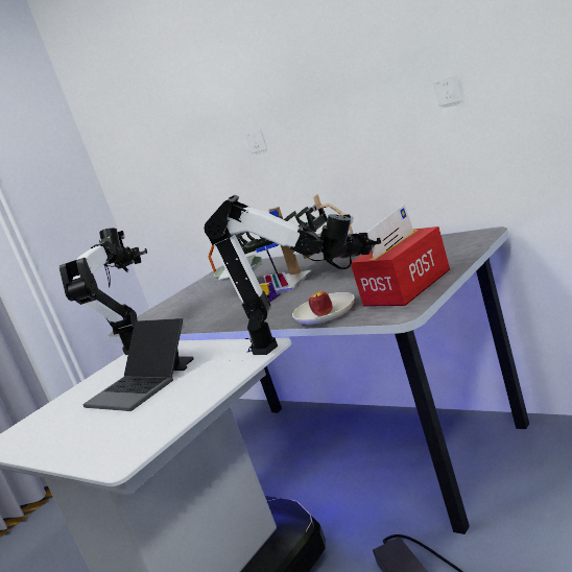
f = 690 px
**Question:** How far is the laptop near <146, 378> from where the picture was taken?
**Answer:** 2.02m or so.

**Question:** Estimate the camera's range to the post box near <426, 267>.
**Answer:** Around 2.04m.

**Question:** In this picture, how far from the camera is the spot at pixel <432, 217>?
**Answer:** Depth: 2.54m.

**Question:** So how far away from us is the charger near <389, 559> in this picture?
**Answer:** Somewhere near 2.02m.

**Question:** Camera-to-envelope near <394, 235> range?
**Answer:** 2.06m.

